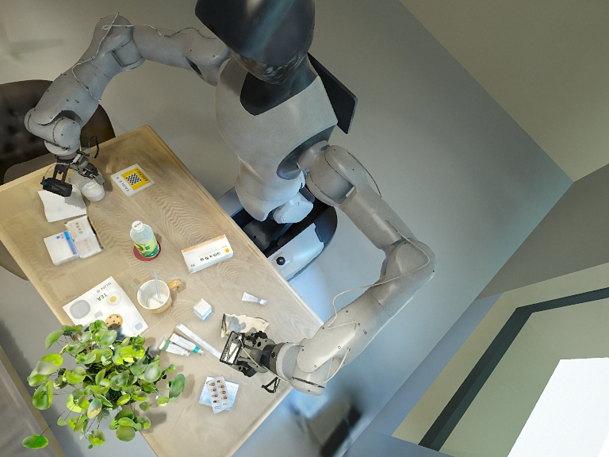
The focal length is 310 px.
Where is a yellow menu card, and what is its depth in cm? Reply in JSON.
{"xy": [134, 184], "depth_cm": 120.7}
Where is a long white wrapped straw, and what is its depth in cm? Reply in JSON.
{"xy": [218, 354], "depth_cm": 103.8}
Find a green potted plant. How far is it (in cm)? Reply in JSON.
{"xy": [119, 376], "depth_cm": 76.6}
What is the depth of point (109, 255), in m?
1.08
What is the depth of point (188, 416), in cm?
95.1
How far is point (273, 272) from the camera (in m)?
1.21
